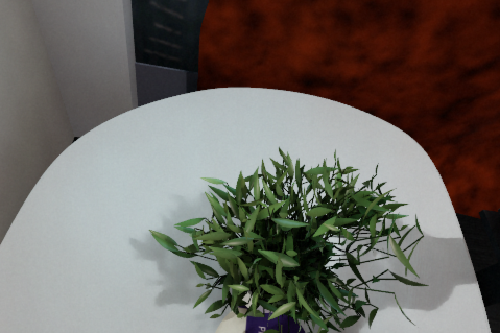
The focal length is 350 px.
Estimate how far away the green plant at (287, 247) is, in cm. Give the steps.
Physical size ≈ 15.5 cm
Edge pixels: (279, 148), (294, 321)
Size in pixels = √((294 - 279)² + (321 - 148)²) = 174 px
Distance = focal length × physical size / size in pixels = 350 × 15.5 / 174 = 31.2 cm
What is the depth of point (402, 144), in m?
0.680
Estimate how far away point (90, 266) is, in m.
0.448
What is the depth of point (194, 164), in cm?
56.8
